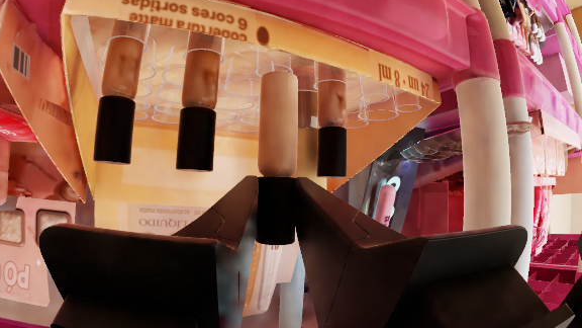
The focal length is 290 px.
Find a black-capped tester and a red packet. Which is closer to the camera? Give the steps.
Black-capped tester: pixel (273, 129), depth ≈ 10.3 cm
Red packet: pixel (21, 129), depth ≈ 14.0 cm
Compare the depths: 10.3 < 14.0
Closer: black-capped tester
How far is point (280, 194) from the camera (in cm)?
9.9
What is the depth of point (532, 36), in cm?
42.9
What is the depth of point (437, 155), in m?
0.245
